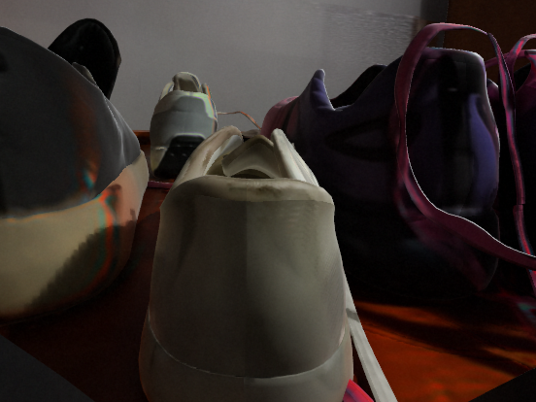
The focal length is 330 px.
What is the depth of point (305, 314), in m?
0.077
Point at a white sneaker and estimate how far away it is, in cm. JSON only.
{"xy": [223, 312], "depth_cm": 7.4}
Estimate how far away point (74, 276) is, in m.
0.130
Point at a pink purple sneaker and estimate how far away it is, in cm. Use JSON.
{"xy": [390, 147], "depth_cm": 15.2}
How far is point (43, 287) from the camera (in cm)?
12.3
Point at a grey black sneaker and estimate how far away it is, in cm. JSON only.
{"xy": [37, 201], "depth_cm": 12.5}
